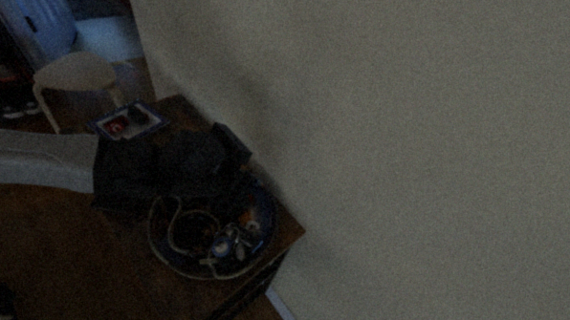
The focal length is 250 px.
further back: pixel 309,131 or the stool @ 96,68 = stool @ 96,68
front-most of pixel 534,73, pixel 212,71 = pixel 534,73
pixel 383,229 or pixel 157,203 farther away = pixel 157,203
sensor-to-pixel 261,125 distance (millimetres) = 567
